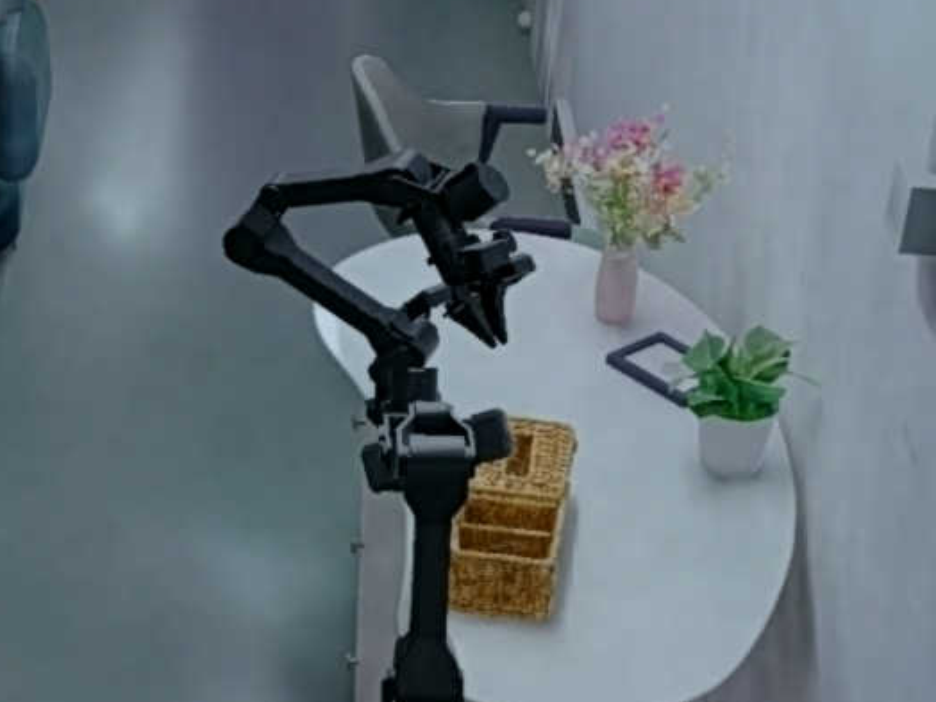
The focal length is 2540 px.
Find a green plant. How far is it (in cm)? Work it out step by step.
Location: (727, 379)
Edges: (698, 441), (777, 335)
Apparent span = √((777 − 698)² + (441 − 335)²) = 132 px
Real span ≈ 17.8 cm
Distance from the camera = focal length × real span ÷ apparent span = 2540 × 17.8 ÷ 132 = 342.5 cm
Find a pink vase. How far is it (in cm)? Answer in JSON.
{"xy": [624, 272], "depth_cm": 369.2}
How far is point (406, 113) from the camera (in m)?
4.59
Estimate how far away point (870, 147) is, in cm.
308.3
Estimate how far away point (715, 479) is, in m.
3.41
